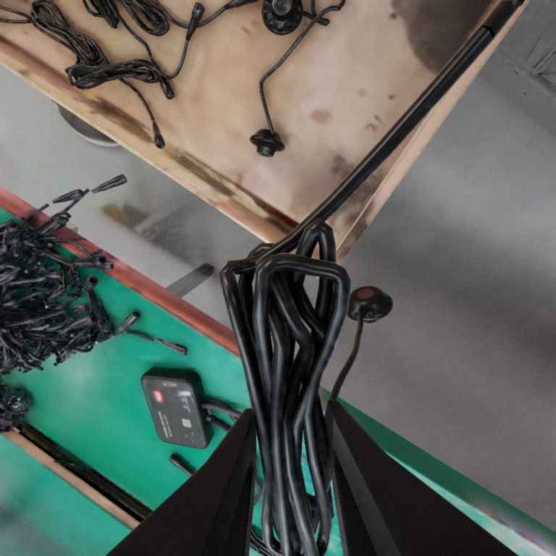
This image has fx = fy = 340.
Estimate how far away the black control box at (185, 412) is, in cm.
42.0
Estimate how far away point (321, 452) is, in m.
0.10
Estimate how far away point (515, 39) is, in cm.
58.7
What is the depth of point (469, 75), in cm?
27.4
